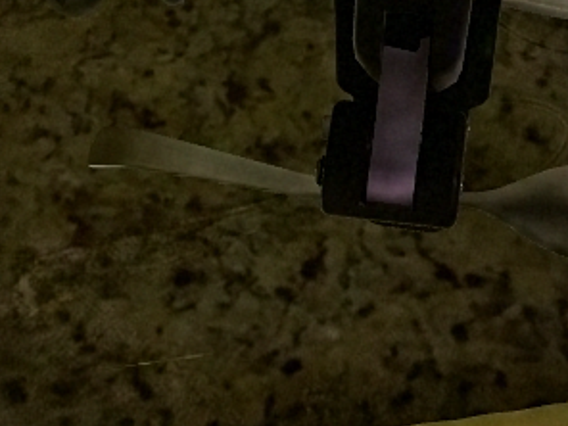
Q1. If I'm looking through this camera, how far away is point (71, 144)?
A1. Estimated at 41.8cm.

Q2. If I'm looking through this camera, how far away is point (304, 154)?
A2. Estimated at 41.1cm.

Q3. If I'm looking through this camera, how far away is point (392, 154)?
A3. Estimated at 25.4cm.

Q4. If I'm looking through this camera, how far away is point (313, 407)?
A4. Estimated at 36.3cm.

Q5. If I'm looking through this camera, how far away is point (190, 402)?
A5. Estimated at 36.5cm.

